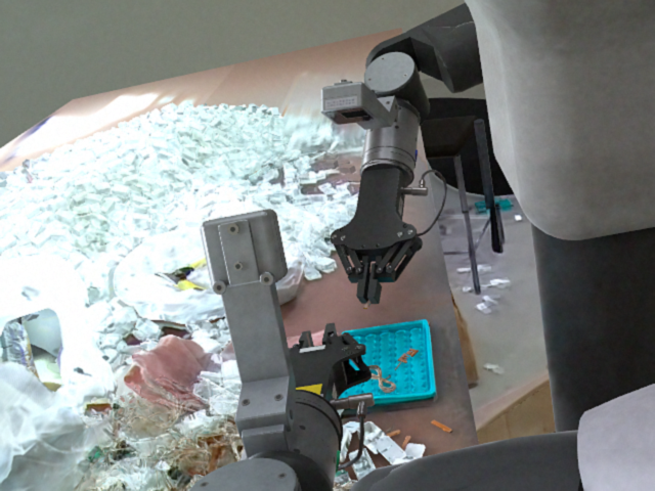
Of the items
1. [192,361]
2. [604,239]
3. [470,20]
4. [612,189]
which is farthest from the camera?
[470,20]

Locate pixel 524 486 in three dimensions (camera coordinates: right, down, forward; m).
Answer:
(0.076, 0.092, 0.284)

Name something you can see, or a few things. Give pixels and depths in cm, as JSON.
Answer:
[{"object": "open white case", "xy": [370, 434], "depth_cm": 64.1}]

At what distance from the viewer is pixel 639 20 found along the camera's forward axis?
0.423 metres

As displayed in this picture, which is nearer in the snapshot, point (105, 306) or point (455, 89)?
point (455, 89)

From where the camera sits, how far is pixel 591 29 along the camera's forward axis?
0.425m

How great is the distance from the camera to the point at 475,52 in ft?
2.636

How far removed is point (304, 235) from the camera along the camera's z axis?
983 mm

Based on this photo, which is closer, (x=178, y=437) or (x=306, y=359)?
(x=306, y=359)

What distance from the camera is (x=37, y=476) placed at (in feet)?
1.896

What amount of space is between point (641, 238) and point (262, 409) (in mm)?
288

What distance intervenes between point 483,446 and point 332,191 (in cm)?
87.1

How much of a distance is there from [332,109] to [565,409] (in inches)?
13.02

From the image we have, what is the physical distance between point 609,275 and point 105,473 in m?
0.418

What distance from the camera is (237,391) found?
0.658m

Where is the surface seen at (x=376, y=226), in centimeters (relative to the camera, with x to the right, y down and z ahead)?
(4.8, -1.9, 73.9)

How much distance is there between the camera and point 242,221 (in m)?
0.425

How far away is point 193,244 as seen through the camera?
104.6cm
